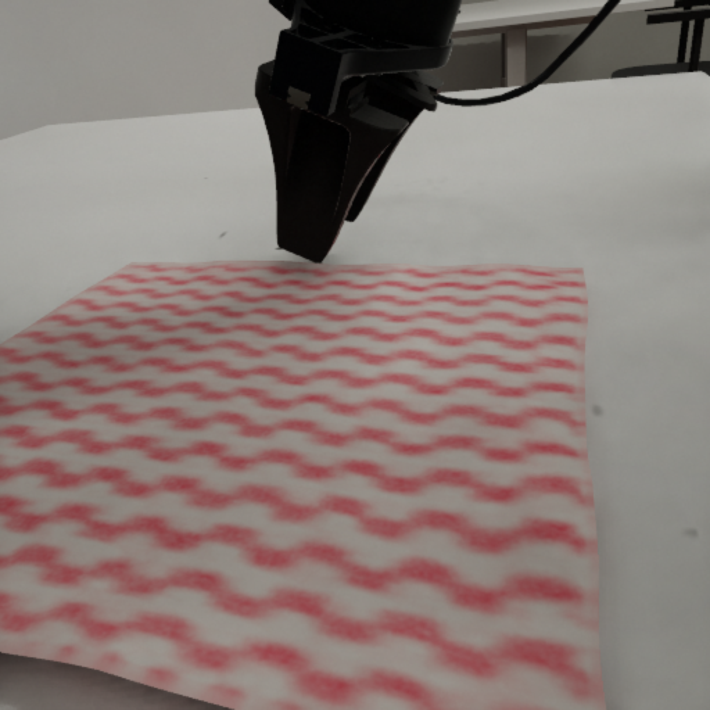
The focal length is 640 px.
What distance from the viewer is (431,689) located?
4.49 inches

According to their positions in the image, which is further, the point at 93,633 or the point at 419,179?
the point at 419,179

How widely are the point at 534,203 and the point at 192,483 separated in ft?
0.863

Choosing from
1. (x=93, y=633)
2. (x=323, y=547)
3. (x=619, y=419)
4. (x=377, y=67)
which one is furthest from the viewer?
(x=377, y=67)

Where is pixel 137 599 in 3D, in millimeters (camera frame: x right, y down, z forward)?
(-47, 53, 140)

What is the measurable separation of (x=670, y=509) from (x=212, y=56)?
4.622 feet

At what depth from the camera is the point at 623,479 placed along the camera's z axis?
16.2 cm

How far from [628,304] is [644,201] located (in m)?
0.126

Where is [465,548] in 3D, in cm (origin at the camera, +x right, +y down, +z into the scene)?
(2.5, 4.4, 14.6)

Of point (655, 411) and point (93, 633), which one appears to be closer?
point (93, 633)

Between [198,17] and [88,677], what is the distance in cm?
139.3

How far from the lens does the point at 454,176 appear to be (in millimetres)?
427

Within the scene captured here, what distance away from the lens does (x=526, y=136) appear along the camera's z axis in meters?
0.505

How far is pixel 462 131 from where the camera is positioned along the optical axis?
1.807ft

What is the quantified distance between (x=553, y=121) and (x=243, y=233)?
1.032 feet

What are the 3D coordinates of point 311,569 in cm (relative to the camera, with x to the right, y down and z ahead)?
(-1.0, 4.9, 14.6)

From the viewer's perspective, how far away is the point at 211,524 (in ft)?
0.529

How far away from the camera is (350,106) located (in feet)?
0.718

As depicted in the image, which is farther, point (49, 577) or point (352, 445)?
point (352, 445)

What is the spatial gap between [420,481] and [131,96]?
43.39 inches

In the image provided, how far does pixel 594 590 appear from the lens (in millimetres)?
131

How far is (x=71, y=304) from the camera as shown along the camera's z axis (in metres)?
0.301

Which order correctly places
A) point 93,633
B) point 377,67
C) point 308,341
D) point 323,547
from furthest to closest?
point 308,341 → point 377,67 → point 323,547 → point 93,633
